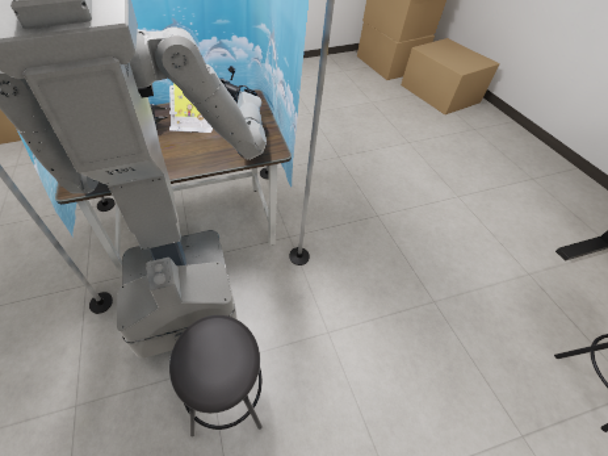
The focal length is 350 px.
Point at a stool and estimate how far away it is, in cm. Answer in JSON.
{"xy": [208, 385], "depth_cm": 116.4}
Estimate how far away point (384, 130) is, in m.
2.85
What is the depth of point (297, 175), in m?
2.51
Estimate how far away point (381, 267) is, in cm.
197.9
